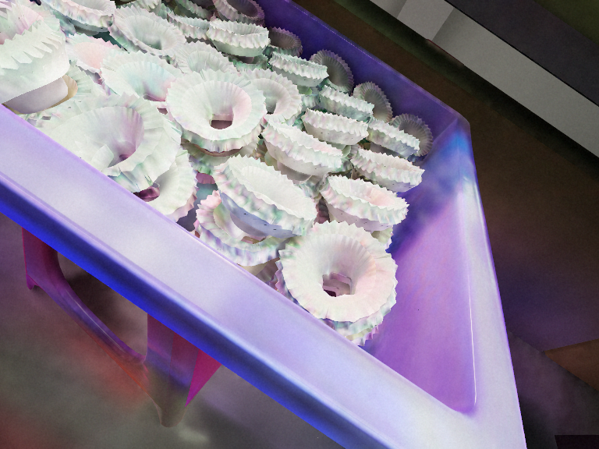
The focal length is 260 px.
<question>How far is the white serrated ring at (147, 137) from me, looking through this camera?</question>
<answer>131 millimetres</answer>
<question>What depth would a depth sensor at the camera report for the surface at (272, 207)?</question>
<answer>129 millimetres</answer>
<question>Say the depth of the purple stand at (178, 367).</question>
<answer>321 millimetres</answer>
<question>Tell me the distance from the viewpoint to the surface at (108, 385).</question>
<answer>456 millimetres</answer>
<question>How far off is the surface at (35, 287) from whoever took this picture?</question>
<answer>499 millimetres</answer>
<question>How much farther from the camera is the surface at (546, 357) than the surface at (377, 76)?</question>
<answer>586 millimetres</answer>
<question>depth of the surface at (37, 91)</question>
<answer>147 millimetres</answer>
